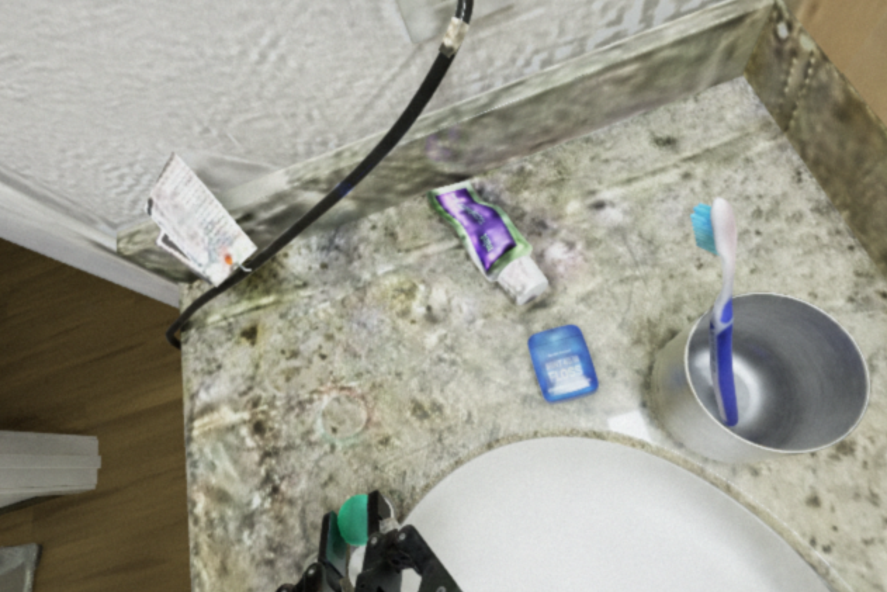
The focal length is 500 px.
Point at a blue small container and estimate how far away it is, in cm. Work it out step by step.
Position in the image: (560, 362)
Edges: (551, 329), (574, 400)
Span in the image = √((574 - 551)² + (400 - 329)²) = 75 px
Actual span ≈ 5.3 cm
Distance from the camera = focal length · actual span / span in the image = 500 · 5.3 / 75 = 35.3 cm
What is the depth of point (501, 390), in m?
0.380
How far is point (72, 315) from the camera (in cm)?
164.2
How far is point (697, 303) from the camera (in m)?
0.366
